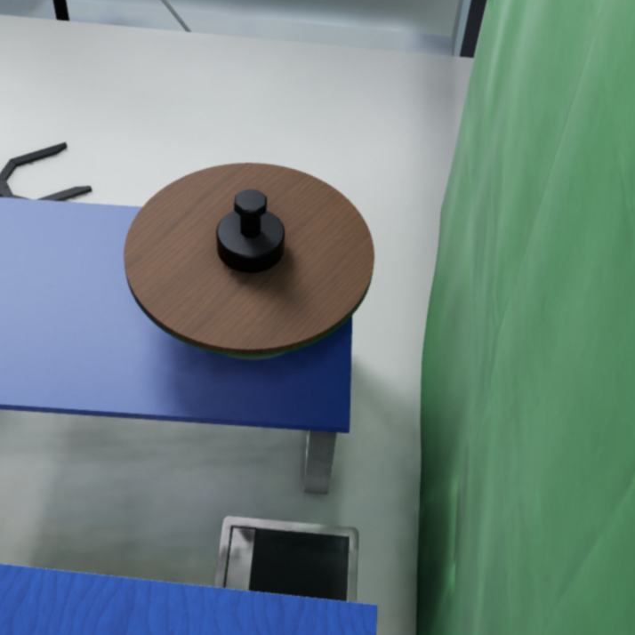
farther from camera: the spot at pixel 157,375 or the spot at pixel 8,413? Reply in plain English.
The farther one is the spot at pixel 8,413.
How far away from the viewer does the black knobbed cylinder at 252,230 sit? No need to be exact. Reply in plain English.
I'd say 57 cm.
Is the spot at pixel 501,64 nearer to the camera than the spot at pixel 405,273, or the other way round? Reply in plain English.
It looks like the spot at pixel 501,64 is nearer.
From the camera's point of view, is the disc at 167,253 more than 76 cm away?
no
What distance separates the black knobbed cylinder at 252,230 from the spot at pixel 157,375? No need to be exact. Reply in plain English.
Roughly 11 cm in a straight line.
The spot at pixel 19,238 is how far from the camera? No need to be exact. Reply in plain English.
The depth is 67 cm.
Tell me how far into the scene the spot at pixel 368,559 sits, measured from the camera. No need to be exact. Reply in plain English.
Depth: 66 cm.
